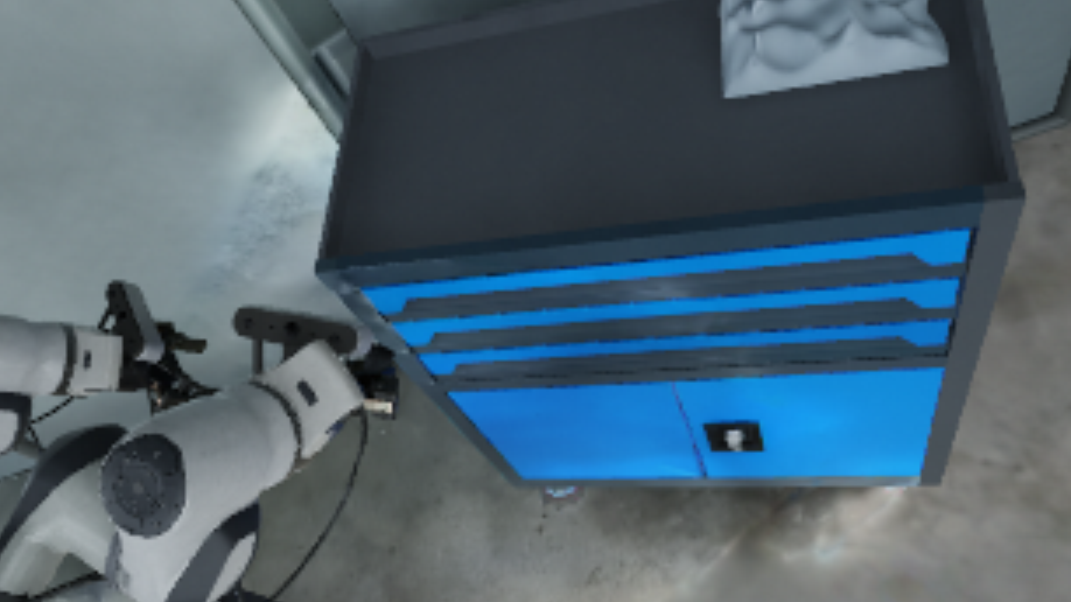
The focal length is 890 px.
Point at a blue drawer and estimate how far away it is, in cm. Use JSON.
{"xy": [754, 313], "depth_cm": 113.2}
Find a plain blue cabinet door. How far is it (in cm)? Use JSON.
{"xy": [530, 425], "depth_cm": 153.9}
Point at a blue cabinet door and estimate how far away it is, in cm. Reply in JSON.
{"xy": [848, 407], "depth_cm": 133.6}
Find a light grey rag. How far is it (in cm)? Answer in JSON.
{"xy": [887, 29], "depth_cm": 102.2}
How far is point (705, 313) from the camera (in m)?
1.15
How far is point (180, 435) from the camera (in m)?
0.61
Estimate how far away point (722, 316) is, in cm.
114.7
